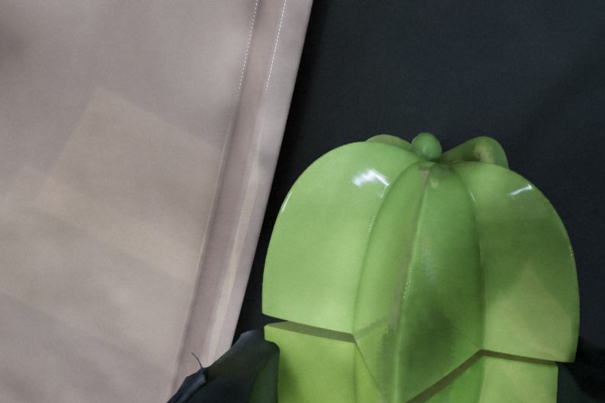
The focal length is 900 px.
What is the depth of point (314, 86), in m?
0.22
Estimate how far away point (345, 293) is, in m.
0.13
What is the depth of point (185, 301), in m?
0.24
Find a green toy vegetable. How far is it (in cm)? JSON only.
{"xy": [371, 246], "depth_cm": 12.9}
